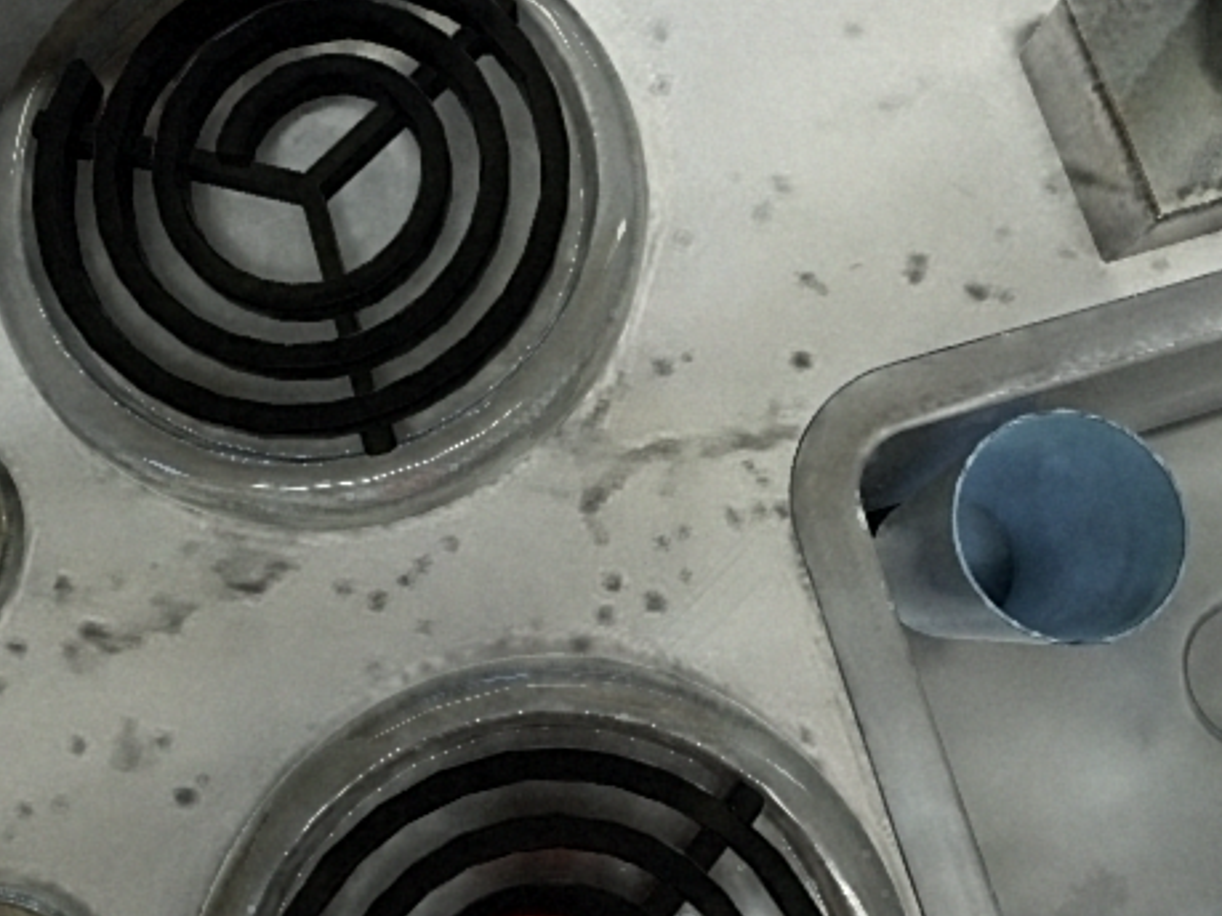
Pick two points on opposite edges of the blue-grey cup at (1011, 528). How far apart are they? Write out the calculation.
Real size: about 6.7 cm
Edges: (879, 528), (1189, 528)
Size in the image = 1189 - 879 = 310 px
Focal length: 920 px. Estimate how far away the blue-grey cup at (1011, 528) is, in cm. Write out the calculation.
Depth = focal length * real size / size in the image = 920 * 6.7 / 310 = 19.9 cm
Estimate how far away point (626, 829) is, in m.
0.16
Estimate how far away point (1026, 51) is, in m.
0.20
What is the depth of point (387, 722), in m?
0.17
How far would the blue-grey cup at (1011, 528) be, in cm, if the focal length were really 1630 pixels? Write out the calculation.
Depth = focal length * real size / size in the image = 1630 * 6.7 / 310 = 35.2 cm
